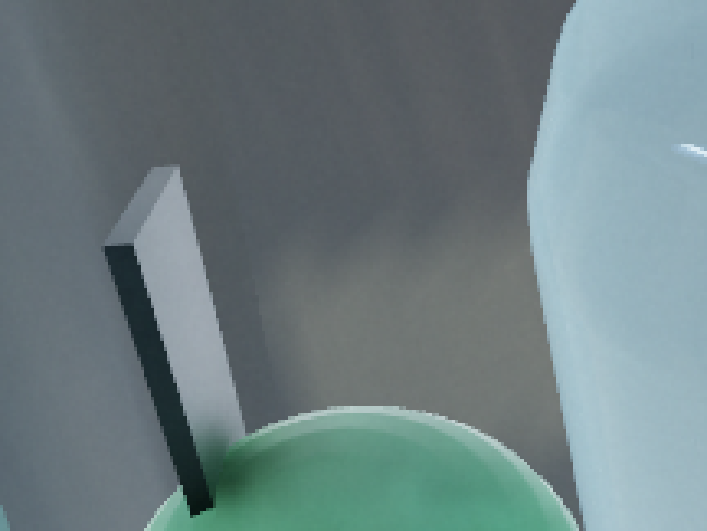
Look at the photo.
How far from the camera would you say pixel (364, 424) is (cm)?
12.3
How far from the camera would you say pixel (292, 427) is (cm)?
12.5
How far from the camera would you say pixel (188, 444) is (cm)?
11.3
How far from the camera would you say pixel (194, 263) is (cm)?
12.0
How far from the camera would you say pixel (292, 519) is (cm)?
11.4
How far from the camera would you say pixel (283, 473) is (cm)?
11.8
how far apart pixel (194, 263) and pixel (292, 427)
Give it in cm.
1.6
